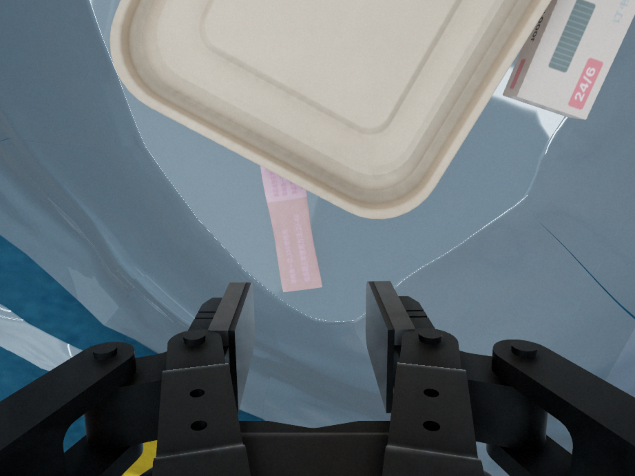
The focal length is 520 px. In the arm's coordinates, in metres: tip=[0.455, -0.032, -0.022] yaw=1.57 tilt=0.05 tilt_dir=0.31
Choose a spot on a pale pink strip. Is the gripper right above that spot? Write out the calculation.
Pale pink strip: at (304, 262)
Going straight down, the gripper lands at: (305, 241)
Error right in the image ≈ -0.001 m
Error up in the image ≈ -0.010 m
Image right, in the arm's axes = (cos(yaw), sin(yaw)) = (cos(1.57), sin(1.57)) = (0.001, 1.000)
Image up, in the arm's axes = (-sin(yaw), cos(yaw)) = (-1.000, 0.001)
Move = error right × image right + error up × image up = -0.001 × (0.001, 1.000) + (-0.010) × (-1.000, 0.001) = (0.010, -0.001) m
New position = tip + move = (0.455, -0.032) + (0.010, -0.001) = (0.465, -0.033) m
Length of the move = √(0.010² + (-0.001)²) = 0.010 m
Lined up (within 0.02 m)? 0.010 < 0.02, so yes
